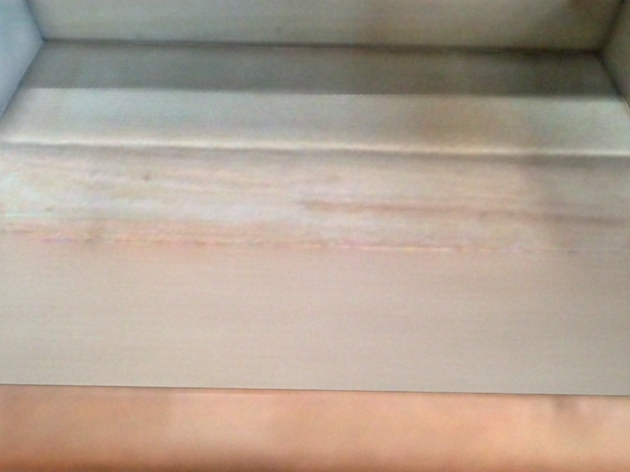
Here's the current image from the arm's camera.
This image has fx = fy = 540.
Query: 0.3 m — is the point at (499, 286) closer than that to the camera? (yes/no)
Result: yes
Query: 0.1 m — is the point at (37, 180) closer than that to the camera? (yes/no)
Result: no
Query: 0.5 m — is the point at (308, 110) closer than that to the camera? (yes/no)
Result: yes
Query: 0.1 m — is the point at (627, 360) closer than that to the camera? (yes/no)
Result: no
Query: 0.1 m — is the point at (309, 370) closer than that to the camera? (yes/no)
Result: no
Query: 0.13 m — is the point at (480, 203) closer than that to the camera? (yes/no)
Result: no
Query: Not the pixel distance, the real one: how far is the point at (308, 110) from the point at (480, 203)? [meters]
Result: 0.108
